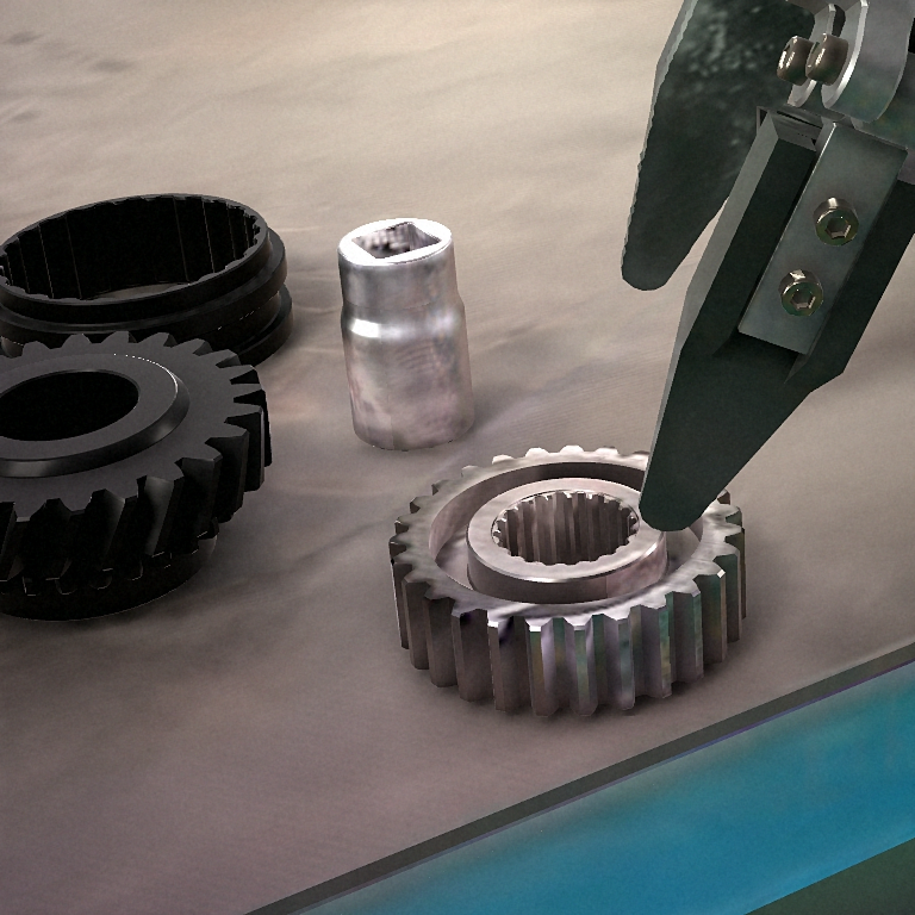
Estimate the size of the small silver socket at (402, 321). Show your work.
Physical size: about 4.4 cm
Edges: (393, 219), (415, 450)
Size in pixels = sqrt((415 - 393)^2 + (450 - 219)^2) = 232 px
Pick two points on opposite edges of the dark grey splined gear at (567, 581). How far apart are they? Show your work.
Physical size: about 5.5 cm
Edges: (394, 597), (745, 565)
Size in pixels = sqrt((745 - 394)^2 + (597 - 565)^2) = 352 px
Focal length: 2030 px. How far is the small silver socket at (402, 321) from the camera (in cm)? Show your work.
Distance from the camera = focal length * physical size / size in pixels = 2030 * 4.4 / 232 = 38.5 cm
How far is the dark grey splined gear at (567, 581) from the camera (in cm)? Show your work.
Distance from the camera = focal length * physical size / size in pixels = 2030 * 5.5 / 352 = 31.7 cm
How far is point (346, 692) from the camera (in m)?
0.322
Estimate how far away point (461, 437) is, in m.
0.394
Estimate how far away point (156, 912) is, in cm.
28.0
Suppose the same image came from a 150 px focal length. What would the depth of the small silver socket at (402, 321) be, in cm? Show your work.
Distance from the camera = focal length * physical size / size in pixels = 150 * 4.4 / 232 = 2.8 cm
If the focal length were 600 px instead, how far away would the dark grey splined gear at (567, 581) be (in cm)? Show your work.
Distance from the camera = focal length * physical size / size in pixels = 600 * 5.5 / 352 = 9.4 cm
